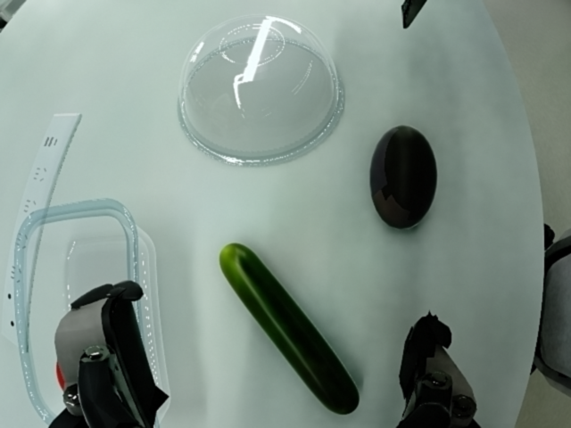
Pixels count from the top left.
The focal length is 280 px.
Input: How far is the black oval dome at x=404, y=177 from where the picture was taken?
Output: about 20.2 cm
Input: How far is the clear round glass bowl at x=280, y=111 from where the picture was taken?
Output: about 20.1 cm
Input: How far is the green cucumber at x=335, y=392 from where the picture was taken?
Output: about 16.8 cm
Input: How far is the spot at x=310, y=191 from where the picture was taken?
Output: about 23.7 cm
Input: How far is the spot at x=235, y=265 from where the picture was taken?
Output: about 19.3 cm
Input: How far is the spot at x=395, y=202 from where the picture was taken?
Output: about 20.7 cm
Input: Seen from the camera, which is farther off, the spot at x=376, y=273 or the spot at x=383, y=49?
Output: the spot at x=383, y=49
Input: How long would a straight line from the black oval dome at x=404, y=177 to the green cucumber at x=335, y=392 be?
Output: about 16.8 cm
